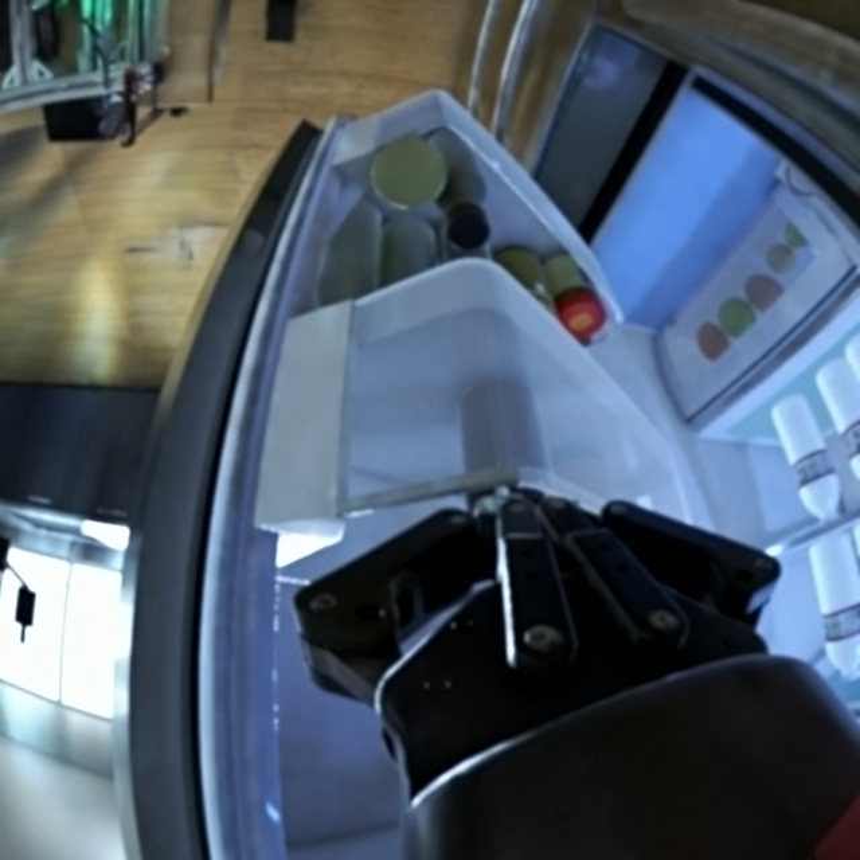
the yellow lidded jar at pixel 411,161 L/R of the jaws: Left
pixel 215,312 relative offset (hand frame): 21.7cm left / 6.9cm up / 19.0cm forward
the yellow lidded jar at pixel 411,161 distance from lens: 24.6cm
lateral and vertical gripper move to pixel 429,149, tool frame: 3.1cm left / 17.7cm up
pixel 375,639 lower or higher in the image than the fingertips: Lower
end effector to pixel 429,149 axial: 13.6cm
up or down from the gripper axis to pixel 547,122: Up
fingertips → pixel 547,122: 44.4cm
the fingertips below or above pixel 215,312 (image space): Below
